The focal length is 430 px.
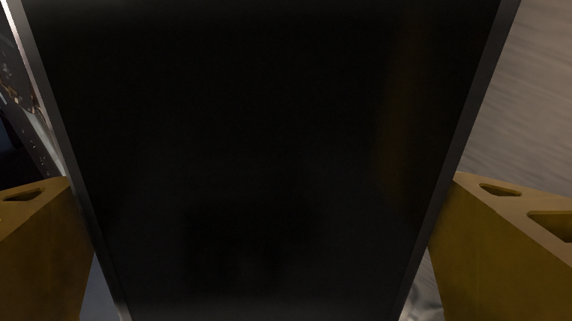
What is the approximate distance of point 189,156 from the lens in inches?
2.87

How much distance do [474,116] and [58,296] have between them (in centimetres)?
7.8

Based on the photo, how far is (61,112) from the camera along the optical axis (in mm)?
65

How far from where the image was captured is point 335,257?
94 mm

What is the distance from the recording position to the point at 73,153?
71mm

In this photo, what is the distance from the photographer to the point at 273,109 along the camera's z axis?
0.223 feet

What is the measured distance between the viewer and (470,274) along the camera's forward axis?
79 millimetres

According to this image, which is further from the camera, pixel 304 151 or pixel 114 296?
pixel 114 296

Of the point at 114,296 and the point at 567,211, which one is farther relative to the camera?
the point at 114,296

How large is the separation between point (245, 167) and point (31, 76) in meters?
0.037

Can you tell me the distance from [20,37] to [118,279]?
0.058 metres

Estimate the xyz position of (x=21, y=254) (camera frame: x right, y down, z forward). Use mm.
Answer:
(-40, 14, 63)

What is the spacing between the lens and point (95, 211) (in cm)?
8.0

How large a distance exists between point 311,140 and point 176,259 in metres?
0.041

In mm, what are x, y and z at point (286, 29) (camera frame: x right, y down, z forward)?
(0, -18, 60)

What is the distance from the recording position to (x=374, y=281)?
10.1cm

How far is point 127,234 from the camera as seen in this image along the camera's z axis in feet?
0.278

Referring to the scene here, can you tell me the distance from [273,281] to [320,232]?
1.9cm

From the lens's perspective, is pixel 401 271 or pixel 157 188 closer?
pixel 157 188

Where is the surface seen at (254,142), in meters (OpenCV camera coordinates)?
(-0.005, -0.003, 0.072)
